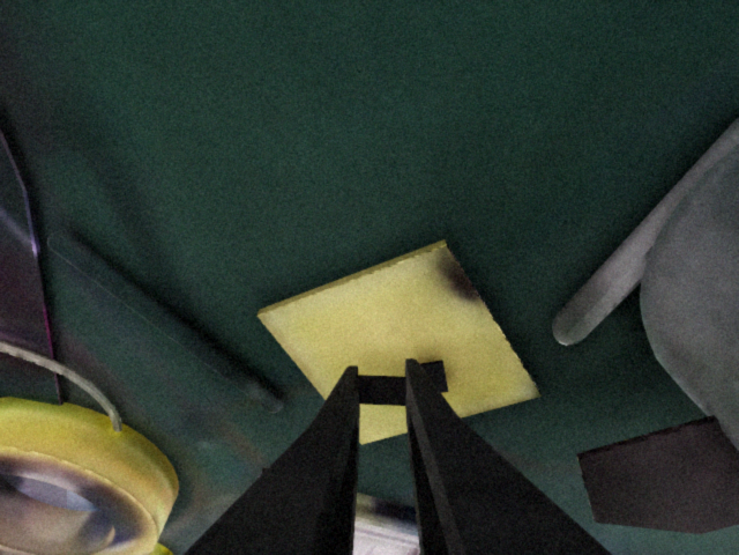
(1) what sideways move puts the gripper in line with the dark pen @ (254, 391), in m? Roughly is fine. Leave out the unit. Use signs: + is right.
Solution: -0.05
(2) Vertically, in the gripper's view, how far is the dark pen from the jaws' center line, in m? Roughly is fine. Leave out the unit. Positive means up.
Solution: -0.02
